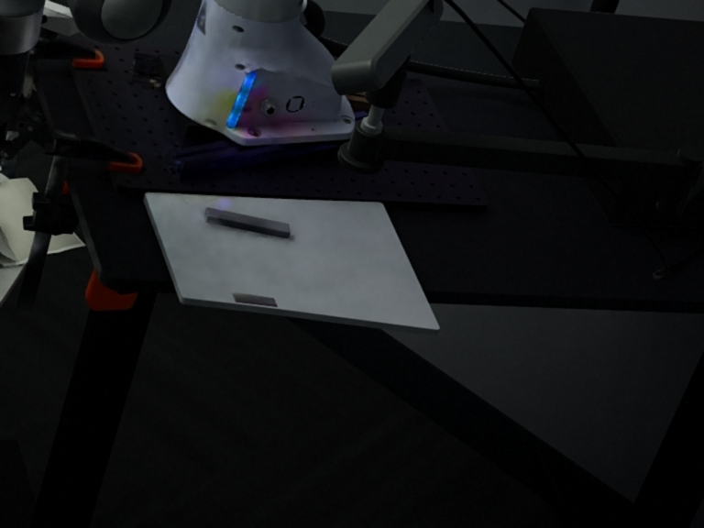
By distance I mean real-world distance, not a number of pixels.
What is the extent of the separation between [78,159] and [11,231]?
0.15 meters

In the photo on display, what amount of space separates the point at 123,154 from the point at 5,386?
1.11 metres

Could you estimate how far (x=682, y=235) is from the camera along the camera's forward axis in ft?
10.04

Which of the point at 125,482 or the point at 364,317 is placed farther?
the point at 125,482

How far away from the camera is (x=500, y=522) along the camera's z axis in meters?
3.91

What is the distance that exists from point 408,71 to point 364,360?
3.316 ft

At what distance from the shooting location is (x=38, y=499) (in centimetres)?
331.8

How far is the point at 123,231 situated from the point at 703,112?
0.80 m

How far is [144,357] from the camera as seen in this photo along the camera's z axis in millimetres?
3997

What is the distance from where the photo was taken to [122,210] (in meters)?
2.79

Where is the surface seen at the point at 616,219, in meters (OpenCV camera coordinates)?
(0.317, -0.053, 3.029)

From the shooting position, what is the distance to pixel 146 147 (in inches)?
113.34

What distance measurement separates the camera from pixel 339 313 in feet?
8.92

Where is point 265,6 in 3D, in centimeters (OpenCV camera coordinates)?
(-9.6, -28.6, 281.0)

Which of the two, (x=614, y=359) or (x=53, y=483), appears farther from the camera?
(x=614, y=359)

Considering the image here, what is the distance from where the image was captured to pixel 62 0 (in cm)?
312.4

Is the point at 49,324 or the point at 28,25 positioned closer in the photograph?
the point at 28,25
